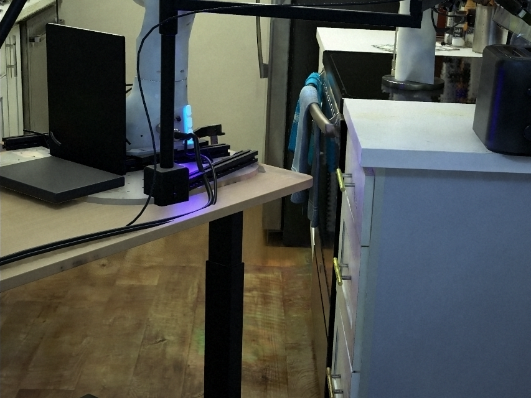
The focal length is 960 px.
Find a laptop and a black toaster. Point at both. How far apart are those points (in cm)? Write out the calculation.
Laptop: at (83, 131), depth ≈ 188.1 cm
Black toaster: at (514, 87), depth ≈ 186.4 cm
Difference across the image ≈ 84.4 cm
Depth difference = 188.1 - 186.4 = 1.7 cm
Total distance = √(difference across the image² + depth difference²) = √(84.4² + 1.7²) = 84.4 cm
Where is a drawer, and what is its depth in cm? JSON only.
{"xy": [362, 189], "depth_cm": 197.8}
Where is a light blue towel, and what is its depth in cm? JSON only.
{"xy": [298, 163], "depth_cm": 277.6}
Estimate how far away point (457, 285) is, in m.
2.024
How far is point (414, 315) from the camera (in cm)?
204.0
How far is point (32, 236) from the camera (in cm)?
159.0
